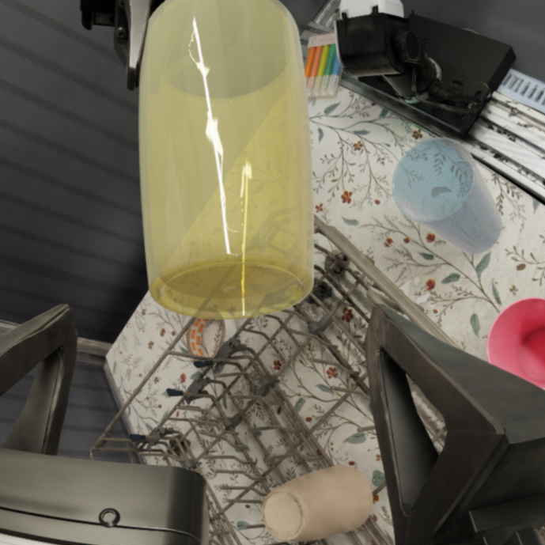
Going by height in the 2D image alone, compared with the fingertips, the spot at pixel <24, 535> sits lower.
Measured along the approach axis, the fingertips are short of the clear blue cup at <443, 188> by 12.8 in.
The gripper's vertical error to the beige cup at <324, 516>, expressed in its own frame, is 12.3 in down.
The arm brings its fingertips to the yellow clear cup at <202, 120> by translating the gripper 0.3 in to the left, 2.0 in up and 2.1 in forward.
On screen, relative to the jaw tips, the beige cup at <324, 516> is lower.
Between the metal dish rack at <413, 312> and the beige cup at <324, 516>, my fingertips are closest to the metal dish rack.
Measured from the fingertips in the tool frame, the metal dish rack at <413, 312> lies 5.7 in to the right, 5.1 in down and 6.6 in forward.
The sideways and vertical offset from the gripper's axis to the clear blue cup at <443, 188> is 8.9 in to the right and 3.4 in down.
